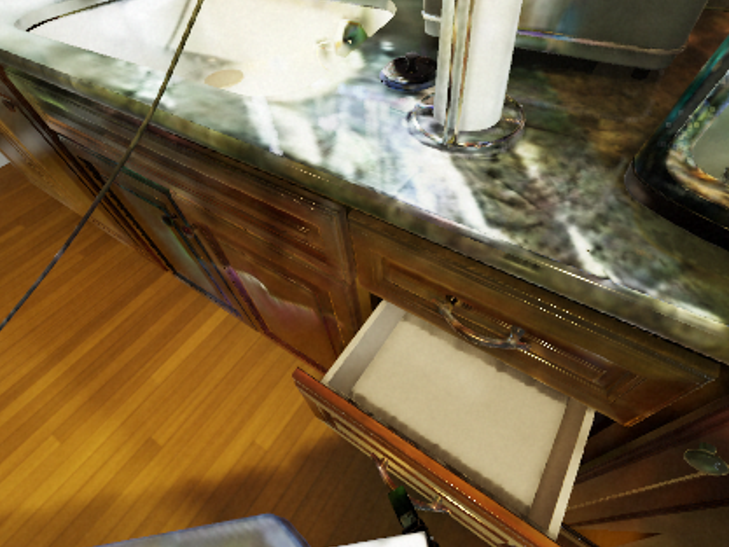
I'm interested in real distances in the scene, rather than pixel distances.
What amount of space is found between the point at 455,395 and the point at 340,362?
19.7cm

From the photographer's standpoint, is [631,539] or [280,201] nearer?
[280,201]

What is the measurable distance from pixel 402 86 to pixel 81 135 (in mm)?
733

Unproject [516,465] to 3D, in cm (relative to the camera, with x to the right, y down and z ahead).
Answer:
(21.1, 26.7, 49.1)

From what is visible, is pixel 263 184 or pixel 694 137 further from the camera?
pixel 263 184

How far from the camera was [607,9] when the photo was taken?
396mm

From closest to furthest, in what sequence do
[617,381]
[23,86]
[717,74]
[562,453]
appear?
[717,74], [617,381], [562,453], [23,86]

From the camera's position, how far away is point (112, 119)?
2.053 ft

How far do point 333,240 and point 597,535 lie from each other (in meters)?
0.747

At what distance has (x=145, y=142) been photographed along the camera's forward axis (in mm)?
601

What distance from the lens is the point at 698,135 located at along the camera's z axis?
25.5cm

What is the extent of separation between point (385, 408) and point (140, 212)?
32.38 inches

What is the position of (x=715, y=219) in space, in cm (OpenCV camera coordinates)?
(26.4, -4.0, 26.4)

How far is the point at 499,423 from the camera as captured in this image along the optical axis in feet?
1.727

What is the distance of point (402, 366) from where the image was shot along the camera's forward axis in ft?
1.953

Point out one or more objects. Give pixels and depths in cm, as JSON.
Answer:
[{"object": "cabinet drawer", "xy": [600, 369], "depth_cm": 34.1}]

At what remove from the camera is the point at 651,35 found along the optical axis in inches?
15.36

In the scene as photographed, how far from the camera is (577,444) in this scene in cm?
40.8
